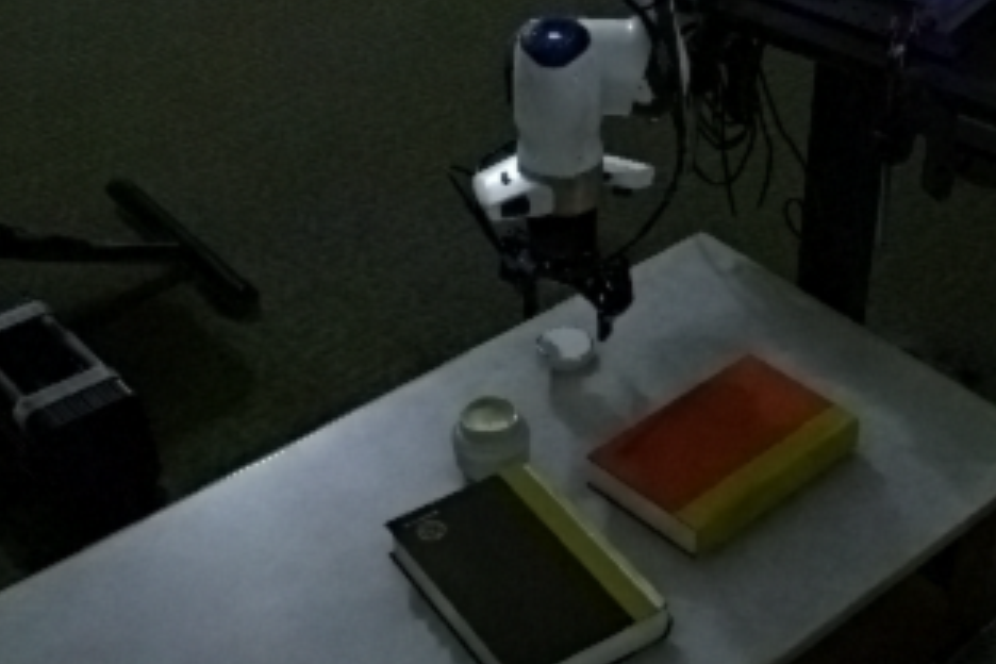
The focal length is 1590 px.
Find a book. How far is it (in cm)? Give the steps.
Pixel: (544, 643)
Opposite edges: (456, 636), (593, 525)
Apparent size = sqrt((593 - 456)**2 + (636 - 525)**2) = 176 px
Actual size ~ 16.7 cm
Distance from the camera = focal length * actual size / apparent size = 1590 * 16.7 / 176 = 150.9 cm
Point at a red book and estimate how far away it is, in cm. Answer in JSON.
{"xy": [700, 464], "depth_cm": 158.4}
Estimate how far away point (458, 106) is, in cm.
305.6
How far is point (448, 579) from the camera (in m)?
1.455
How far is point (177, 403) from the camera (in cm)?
238.0
